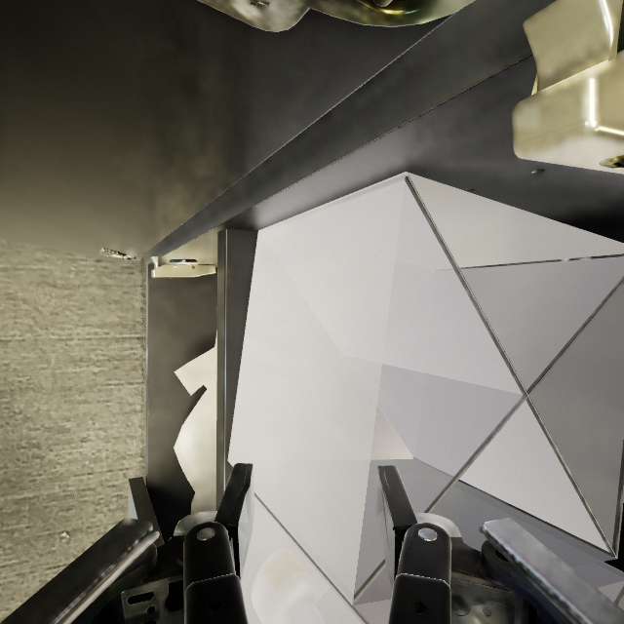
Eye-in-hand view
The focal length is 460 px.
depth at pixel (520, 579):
0.107 meters
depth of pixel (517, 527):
0.118 meters
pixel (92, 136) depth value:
0.160 meters
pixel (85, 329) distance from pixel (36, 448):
0.183 meters
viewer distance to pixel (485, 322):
0.179 meters
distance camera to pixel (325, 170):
0.165 meters
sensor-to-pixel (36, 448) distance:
0.665 meters
